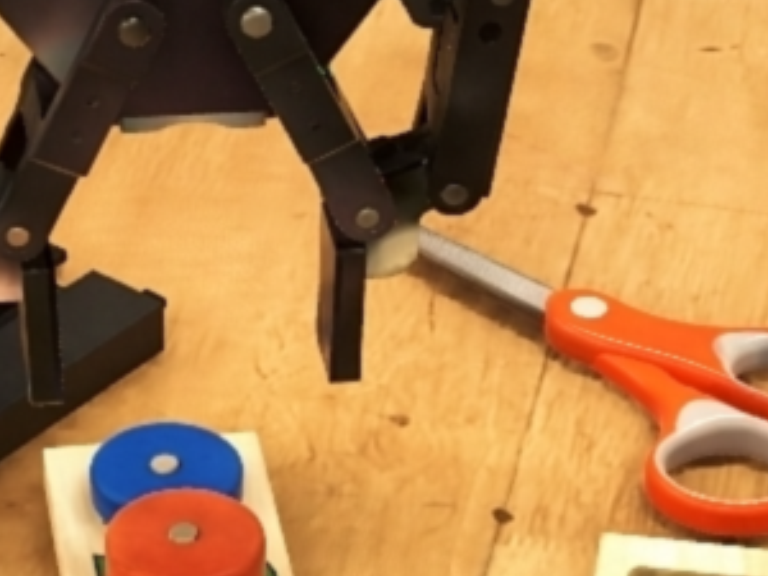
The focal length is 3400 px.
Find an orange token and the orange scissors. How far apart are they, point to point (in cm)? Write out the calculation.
Orange token: pixel (234, 567), depth ≈ 77.4 cm
Orange scissors: pixel (664, 372), depth ≈ 88.7 cm
Difference across the image ≈ 11.5 cm
Depth difference = 88.7 − 77.4 = 11.3 cm
Total distance = √(difference across the image² + depth difference²) = √(11.5² + 11.3²) = 16.1 cm
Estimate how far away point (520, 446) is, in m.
0.873
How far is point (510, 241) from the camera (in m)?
0.945
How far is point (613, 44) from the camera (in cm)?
103.2
